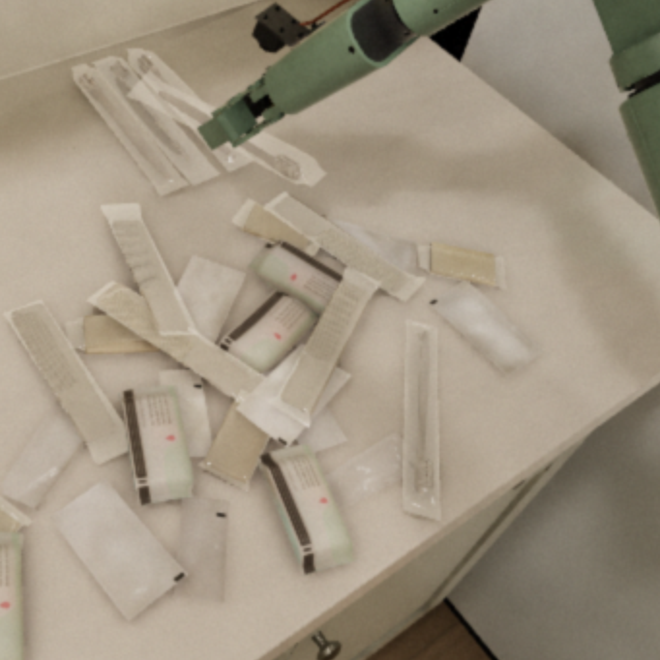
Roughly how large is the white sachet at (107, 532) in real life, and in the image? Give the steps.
Actual span ≈ 9.2 cm
Endpoints: (79, 496), (158, 598)
Apparent span = sqrt((158 - 79)^2 + (598 - 496)^2) = 129 px
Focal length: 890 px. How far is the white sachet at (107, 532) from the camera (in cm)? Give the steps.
Depth = focal length * actual span / apparent span = 890 * 9.2 / 129 = 63.5 cm
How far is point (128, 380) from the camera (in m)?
0.695
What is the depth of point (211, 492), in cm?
64.7
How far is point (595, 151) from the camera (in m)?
0.957
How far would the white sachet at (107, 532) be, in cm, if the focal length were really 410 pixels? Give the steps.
Depth = focal length * actual span / apparent span = 410 * 9.2 / 129 = 29.2 cm
